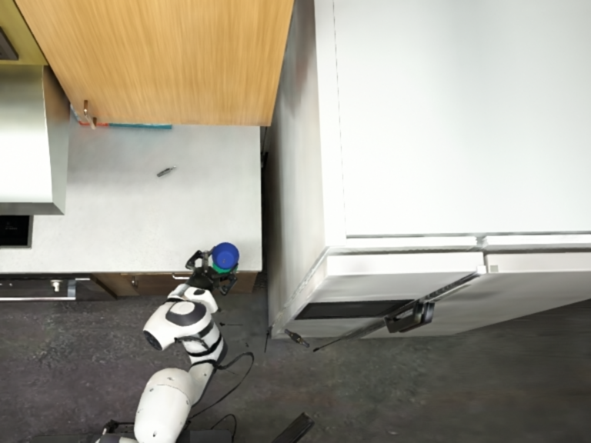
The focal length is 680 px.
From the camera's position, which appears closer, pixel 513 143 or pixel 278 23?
pixel 278 23

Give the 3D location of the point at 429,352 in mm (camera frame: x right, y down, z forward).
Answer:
(583, 573, 2972)

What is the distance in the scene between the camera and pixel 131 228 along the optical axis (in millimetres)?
2083

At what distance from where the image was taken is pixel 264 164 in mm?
3089

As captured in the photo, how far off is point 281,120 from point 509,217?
1.02 m

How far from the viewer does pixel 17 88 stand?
1.33 meters

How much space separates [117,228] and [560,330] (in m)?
2.04

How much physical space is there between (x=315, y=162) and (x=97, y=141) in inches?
39.60

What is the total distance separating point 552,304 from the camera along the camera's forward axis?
6.120 feet

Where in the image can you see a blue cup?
[226, 248]

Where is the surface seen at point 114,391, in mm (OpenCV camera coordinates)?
(-745, 698, 2801)

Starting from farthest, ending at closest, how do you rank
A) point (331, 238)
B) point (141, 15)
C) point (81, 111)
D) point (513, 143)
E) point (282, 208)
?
point (282, 208)
point (81, 111)
point (513, 143)
point (331, 238)
point (141, 15)

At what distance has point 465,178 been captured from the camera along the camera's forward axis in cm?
133.2

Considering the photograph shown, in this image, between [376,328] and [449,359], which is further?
[449,359]

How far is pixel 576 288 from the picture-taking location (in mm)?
1569

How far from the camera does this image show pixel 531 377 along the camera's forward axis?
299.4 cm

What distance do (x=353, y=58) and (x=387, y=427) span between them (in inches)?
76.81

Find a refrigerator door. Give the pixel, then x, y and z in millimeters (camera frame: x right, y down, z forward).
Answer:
[389, 271], at (177, 93, 1278)

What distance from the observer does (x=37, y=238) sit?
80.58 inches
